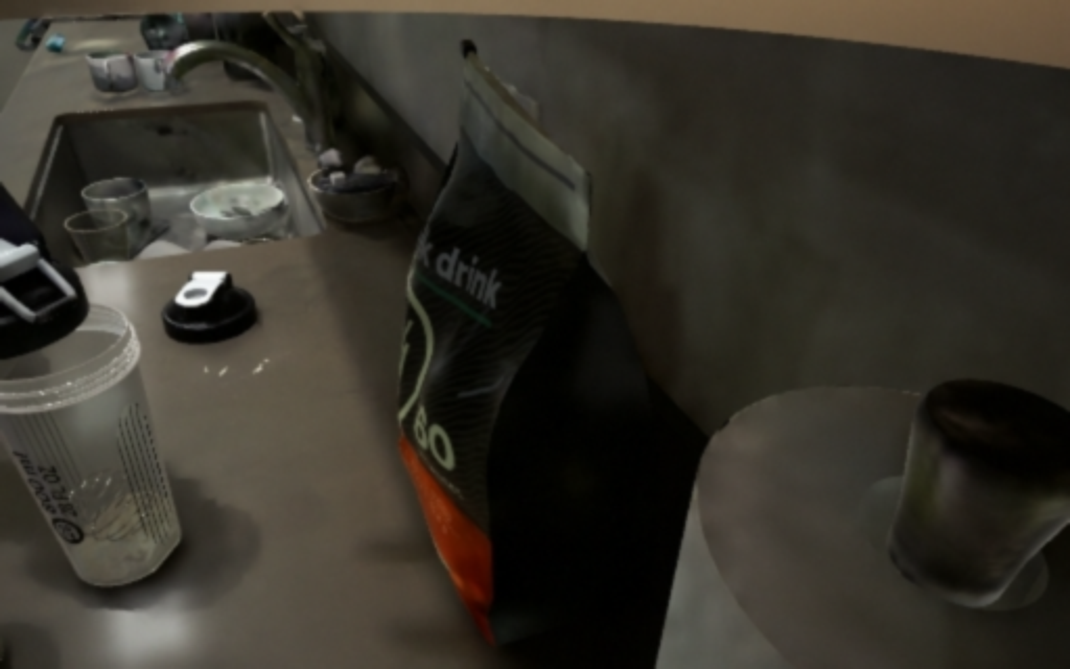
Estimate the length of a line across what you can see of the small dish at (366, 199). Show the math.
Real size ≈ 11.4 cm
Opposite edges: (311, 192), (394, 192)
Size in the image = 394 - 311 = 83 px
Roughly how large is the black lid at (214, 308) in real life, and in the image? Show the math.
Real size ≈ 9.7 cm
Opposite edges: (163, 308), (257, 308)
Size in the image = 257 - 163 = 94 px
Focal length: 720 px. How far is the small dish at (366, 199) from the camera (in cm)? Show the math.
Depth = focal length × real size / size in the image = 720 × 11.4 / 83 = 98.9 cm
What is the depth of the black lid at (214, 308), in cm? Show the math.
Depth = focal length × real size / size in the image = 720 × 9.7 / 94 = 74.3 cm
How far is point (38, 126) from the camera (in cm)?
133.8
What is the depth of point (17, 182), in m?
1.109
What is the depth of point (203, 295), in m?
0.771
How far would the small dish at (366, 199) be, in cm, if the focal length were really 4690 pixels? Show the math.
Depth = focal length × real size / size in the image = 4690 × 11.4 / 83 = 644.2 cm
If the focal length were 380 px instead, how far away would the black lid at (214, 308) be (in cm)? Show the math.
Depth = focal length × real size / size in the image = 380 × 9.7 / 94 = 39.2 cm
